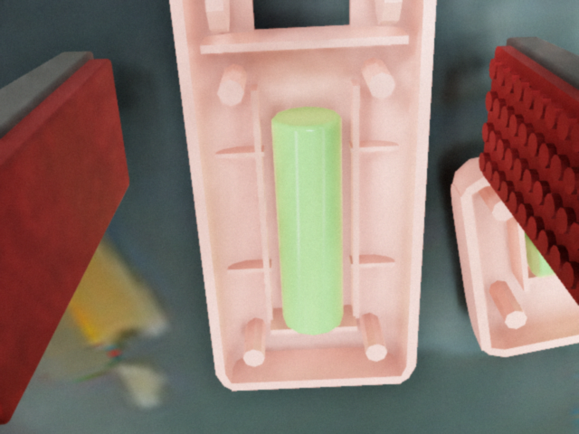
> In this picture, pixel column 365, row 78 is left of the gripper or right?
Right
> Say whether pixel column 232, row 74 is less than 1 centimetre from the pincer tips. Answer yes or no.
No
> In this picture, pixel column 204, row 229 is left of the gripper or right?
Left
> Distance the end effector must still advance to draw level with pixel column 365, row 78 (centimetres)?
1.8 centimetres
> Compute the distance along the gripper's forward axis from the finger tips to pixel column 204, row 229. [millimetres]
13 millimetres
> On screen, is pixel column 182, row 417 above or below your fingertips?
Below
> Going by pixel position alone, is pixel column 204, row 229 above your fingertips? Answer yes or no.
No
